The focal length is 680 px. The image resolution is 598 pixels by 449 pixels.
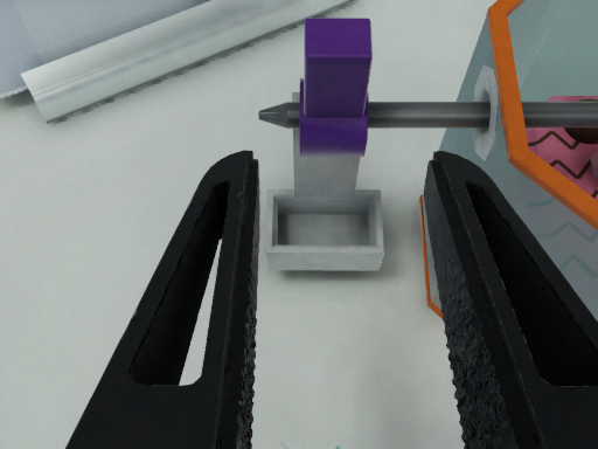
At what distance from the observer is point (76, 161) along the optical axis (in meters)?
0.26

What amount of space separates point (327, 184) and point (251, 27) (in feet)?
0.32

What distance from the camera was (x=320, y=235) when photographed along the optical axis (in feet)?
0.77

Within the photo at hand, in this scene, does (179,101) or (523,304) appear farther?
(179,101)

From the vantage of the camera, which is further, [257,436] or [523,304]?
[257,436]

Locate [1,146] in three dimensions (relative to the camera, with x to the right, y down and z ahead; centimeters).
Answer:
(-11.7, -3.1, 26.7)

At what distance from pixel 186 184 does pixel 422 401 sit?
0.12 m

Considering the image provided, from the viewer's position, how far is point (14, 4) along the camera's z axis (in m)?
0.25

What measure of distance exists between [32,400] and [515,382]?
0.626 feet

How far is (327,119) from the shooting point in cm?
15.8

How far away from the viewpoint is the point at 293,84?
0.916 feet

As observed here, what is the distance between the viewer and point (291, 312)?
0.783 feet

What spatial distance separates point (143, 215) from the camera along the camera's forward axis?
25.4cm

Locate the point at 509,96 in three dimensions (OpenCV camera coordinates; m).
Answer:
(0.047, -0.028, 0.151)

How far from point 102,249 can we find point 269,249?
70 mm

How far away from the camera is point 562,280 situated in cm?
9.3

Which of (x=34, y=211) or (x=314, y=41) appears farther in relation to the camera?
(x=34, y=211)
